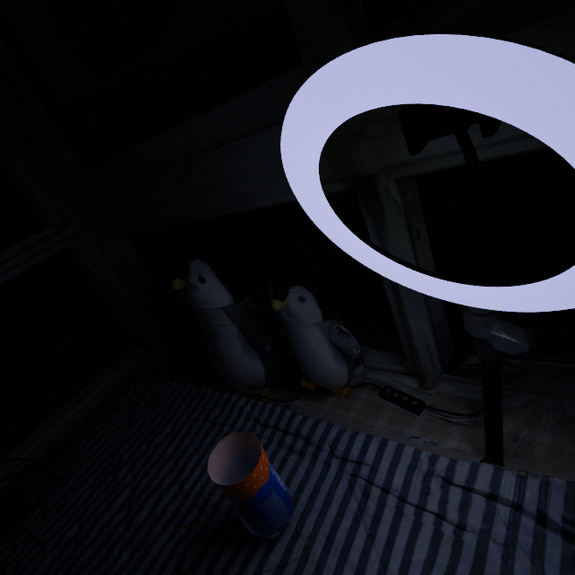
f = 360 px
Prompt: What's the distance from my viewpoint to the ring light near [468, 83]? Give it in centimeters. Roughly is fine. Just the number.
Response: 16

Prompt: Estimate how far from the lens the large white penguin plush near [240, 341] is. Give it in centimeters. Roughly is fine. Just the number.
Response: 63

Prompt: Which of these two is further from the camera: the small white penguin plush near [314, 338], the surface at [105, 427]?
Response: surface at [105, 427]

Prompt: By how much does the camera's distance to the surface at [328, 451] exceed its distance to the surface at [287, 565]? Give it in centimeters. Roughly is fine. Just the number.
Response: 10

